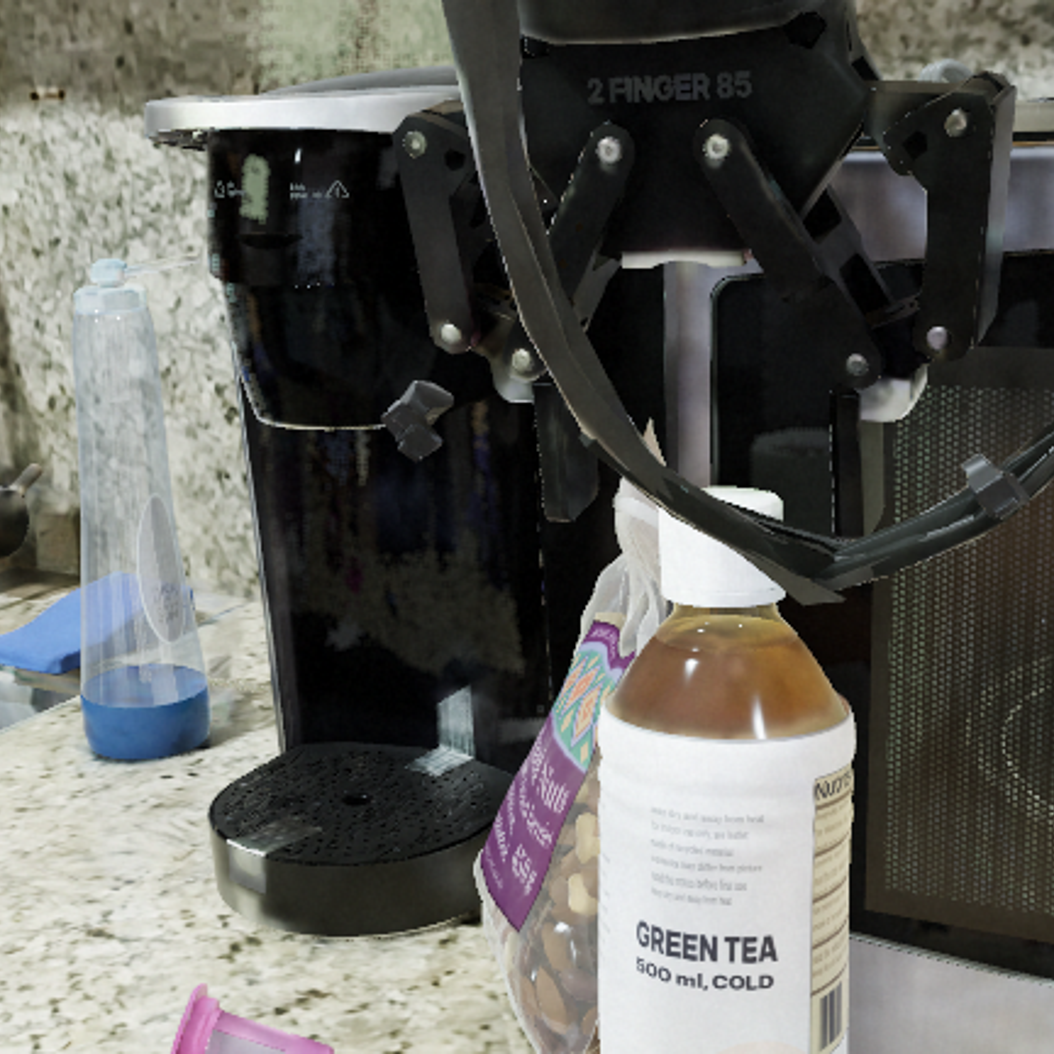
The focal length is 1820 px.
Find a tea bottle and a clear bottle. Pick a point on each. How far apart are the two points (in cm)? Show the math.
Tea bottle: pixel (742, 962), depth ≈ 44.3 cm
Clear bottle: pixel (157, 655), depth ≈ 86.5 cm
Difference in the image plane ≈ 20.6 cm
Depth difference = 86.5 - 44.3 = 42.2 cm
Total distance = √(difference in the image plane² + depth difference²) = √(20.6² + 42.2²) = 47.0 cm
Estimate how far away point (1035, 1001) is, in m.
0.47
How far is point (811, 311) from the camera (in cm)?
40.2
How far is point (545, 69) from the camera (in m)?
0.41
